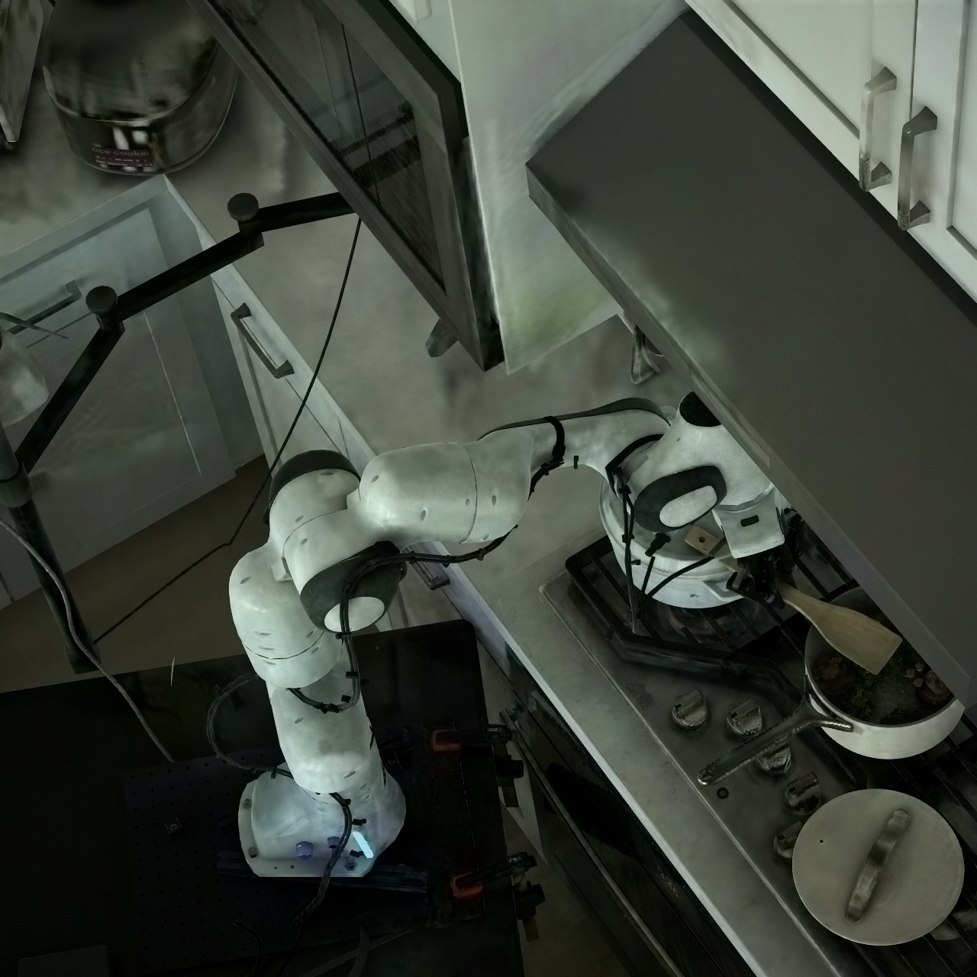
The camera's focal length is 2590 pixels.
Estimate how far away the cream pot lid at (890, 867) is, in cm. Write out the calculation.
Real span ~ 20.3 cm
Opposite edges: (792, 867), (964, 867)
Span in the image = 964 - 792 = 172 px
Depth = focal length * real span / span in the image = 2590 * 20.3 / 172 = 305.7 cm
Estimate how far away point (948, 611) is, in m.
2.366
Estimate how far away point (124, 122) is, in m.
3.734
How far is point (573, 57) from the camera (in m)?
2.654
